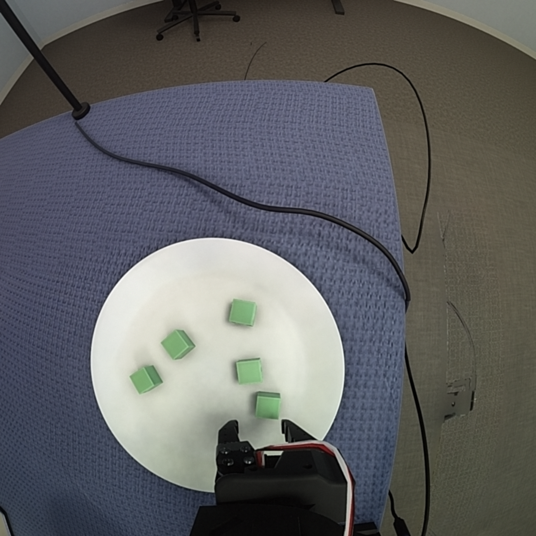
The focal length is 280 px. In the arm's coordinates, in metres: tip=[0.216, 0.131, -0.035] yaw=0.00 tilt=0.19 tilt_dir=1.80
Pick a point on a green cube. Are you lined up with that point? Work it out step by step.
Green cube: pixel (270, 405)
Spot straight below the gripper: (266, 413)
Gap right in the image ≈ 0.003 m
Gap up in the image ≈ 0.007 m
Image right, in the arm's axes = (cos(yaw), sin(yaw)) = (cos(0.00), sin(0.00)) = (1.000, 0.000)
Image up, in the arm's axes = (-sin(yaw), cos(yaw)) = (0.000, 1.000)
Move = gap right · image right + gap up · image up = 0.003 · (1.000, 0.000) + 0.007 · (0.000, 1.000) = (0.003, 0.007) m
Target = tip + move = (0.216, 0.131) + (0.003, 0.007) = (0.219, 0.138) m
Length of the move = √(0.003² + 0.007²) = 0.008 m
Lined up (within 0.02 m)? 0.008 < 0.02, so yes
